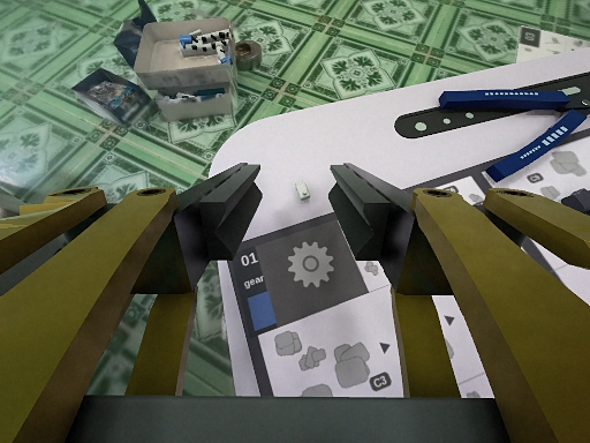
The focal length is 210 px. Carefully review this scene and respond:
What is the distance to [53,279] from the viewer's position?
0.85 inches

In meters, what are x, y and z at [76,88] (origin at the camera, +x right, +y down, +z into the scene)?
(-0.510, -0.311, 0.496)

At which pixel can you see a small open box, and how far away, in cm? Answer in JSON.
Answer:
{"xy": [136, 106], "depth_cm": 49.7}

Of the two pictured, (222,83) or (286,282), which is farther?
(222,83)

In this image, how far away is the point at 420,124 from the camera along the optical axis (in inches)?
6.81

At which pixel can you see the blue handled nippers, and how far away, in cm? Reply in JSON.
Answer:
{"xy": [473, 99], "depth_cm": 16.9}

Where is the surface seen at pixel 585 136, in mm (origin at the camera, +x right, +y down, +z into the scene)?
(226, -66, 165)

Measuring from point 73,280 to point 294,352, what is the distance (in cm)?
11.9

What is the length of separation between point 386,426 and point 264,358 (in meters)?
0.121

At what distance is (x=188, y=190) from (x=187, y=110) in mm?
538

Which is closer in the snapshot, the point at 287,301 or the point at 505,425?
the point at 505,425

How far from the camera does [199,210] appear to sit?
0.062 m

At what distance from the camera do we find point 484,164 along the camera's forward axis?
157mm

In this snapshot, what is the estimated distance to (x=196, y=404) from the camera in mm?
16

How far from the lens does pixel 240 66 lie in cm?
57.5

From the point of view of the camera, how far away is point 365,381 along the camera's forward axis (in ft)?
0.370

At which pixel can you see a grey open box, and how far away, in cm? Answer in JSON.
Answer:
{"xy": [156, 42], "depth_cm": 52.7}

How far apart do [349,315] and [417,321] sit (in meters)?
0.080

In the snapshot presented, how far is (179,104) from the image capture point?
1.567 feet

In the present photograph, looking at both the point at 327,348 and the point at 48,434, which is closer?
the point at 48,434

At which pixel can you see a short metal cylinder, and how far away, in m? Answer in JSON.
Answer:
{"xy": [244, 49], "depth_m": 0.591}
